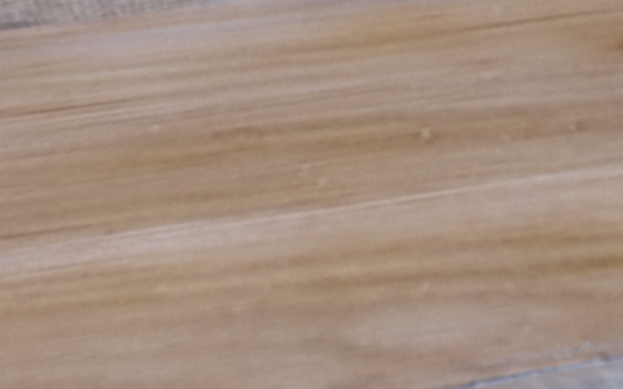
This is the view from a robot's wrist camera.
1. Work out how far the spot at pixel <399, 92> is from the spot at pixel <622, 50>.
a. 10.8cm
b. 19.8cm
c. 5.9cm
a.
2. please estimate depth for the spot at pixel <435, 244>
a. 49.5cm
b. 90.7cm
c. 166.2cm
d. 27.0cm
d.
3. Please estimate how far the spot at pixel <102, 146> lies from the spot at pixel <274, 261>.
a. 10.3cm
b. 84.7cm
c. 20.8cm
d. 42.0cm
a.
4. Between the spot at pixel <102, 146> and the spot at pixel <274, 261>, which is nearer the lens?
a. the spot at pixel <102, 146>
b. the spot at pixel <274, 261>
b.
